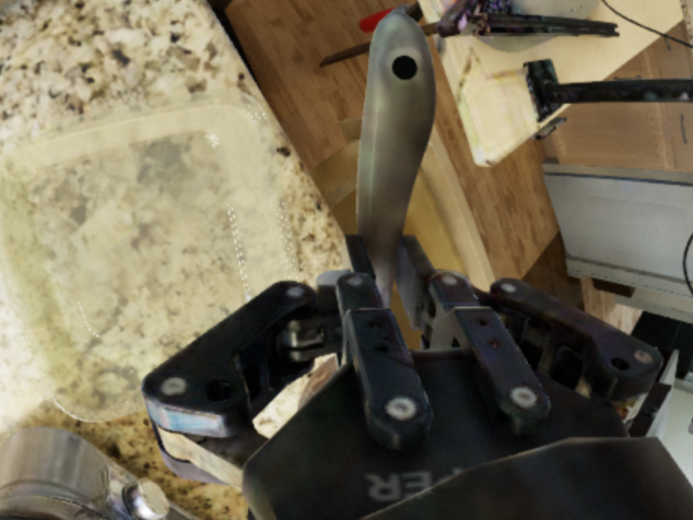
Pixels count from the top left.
Measure the surface at [385, 51] to the surface at [354, 477], straight line. I need it in centimetres.
12.4

Out of the surface at [26, 460] and the surface at [354, 477], which is closer in?
surface at [354, 477]

Which is further into the scene, the surface at [596, 44] or the surface at [519, 167]?
surface at [519, 167]

Quick sanity check: the surface at [385, 51] more than 5.6 centimetres out from the camera?
yes

